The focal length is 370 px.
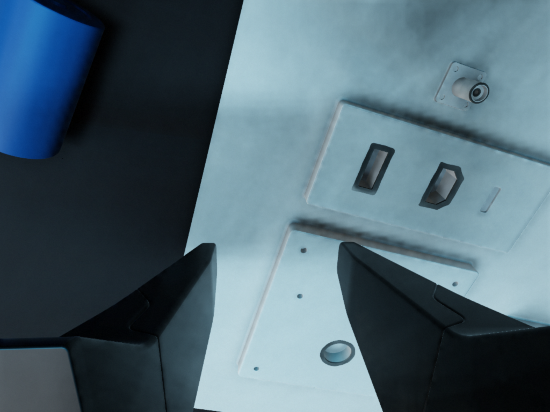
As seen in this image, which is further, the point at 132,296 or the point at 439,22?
the point at 439,22

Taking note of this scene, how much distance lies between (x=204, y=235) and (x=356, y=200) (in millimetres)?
80

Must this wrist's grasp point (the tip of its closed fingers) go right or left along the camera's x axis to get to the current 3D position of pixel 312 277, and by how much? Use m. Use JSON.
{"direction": "right", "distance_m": 0.019}

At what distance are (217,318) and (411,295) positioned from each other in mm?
167

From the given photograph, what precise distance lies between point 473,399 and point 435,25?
0.149 meters

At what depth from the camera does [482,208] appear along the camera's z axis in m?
0.188

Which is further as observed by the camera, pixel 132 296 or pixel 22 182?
pixel 22 182

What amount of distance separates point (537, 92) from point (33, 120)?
214 millimetres

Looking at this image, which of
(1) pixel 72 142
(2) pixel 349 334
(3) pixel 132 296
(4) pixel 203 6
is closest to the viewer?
(3) pixel 132 296

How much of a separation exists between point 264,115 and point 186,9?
0.174 feet

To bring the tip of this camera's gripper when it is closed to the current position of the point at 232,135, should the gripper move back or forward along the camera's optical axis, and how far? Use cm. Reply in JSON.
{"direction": "forward", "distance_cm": 5.9}

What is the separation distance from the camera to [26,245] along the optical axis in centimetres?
19.7

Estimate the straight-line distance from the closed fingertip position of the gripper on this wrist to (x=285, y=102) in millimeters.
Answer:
82

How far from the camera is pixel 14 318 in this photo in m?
0.218

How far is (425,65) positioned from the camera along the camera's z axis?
162mm

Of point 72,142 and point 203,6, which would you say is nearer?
point 203,6

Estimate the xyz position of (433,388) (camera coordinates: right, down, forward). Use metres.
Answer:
(0.028, 0.032, 0.065)

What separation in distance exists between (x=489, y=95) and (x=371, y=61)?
5.8 cm

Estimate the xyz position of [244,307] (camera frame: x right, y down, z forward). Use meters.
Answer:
(-0.018, 0.060, 0.218)

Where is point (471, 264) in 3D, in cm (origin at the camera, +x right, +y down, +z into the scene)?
(11.3, 3.3, 21.3)

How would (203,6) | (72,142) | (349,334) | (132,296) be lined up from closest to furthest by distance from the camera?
(132,296)
(203,6)
(72,142)
(349,334)

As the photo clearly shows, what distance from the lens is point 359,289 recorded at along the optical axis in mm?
93

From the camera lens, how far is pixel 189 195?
190mm

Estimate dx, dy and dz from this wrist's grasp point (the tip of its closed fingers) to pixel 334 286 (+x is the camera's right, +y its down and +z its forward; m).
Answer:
(0.032, 0.028, 0.092)

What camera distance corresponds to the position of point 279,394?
0.835 ft

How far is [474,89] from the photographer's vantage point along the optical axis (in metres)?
0.154

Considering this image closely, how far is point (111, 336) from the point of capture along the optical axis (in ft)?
0.187
